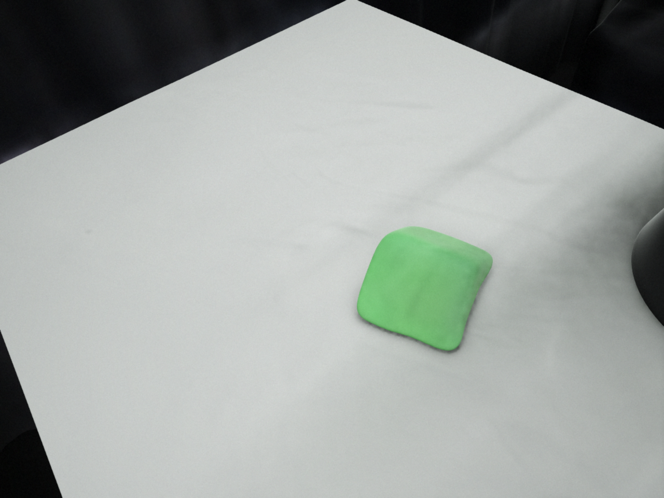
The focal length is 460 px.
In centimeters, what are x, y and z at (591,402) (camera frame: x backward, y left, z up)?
(-30.6, -17.1, -10.2)

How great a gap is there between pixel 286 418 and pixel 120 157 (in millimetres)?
367

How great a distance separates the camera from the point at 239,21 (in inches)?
33.74

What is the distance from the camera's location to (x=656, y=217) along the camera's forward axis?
0.363 m

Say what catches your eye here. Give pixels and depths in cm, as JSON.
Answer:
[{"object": "green rounded square block", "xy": [410, 280], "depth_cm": 33.5}]

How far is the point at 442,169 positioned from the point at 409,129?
7.2 centimetres

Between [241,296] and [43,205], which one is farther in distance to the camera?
[43,205]

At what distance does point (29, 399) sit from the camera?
13.89 inches

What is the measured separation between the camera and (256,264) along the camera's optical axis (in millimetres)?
409

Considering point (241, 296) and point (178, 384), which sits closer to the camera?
point (178, 384)

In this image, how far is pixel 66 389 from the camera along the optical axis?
13.95 inches

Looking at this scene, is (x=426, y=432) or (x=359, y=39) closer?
(x=426, y=432)

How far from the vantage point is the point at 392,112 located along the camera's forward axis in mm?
522

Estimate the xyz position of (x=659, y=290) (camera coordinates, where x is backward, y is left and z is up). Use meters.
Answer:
(-0.331, -0.234, -0.029)

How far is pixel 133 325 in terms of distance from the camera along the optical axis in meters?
0.384

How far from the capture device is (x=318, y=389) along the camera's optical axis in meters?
0.332

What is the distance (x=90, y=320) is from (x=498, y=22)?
138.8 cm

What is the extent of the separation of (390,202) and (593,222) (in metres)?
0.175
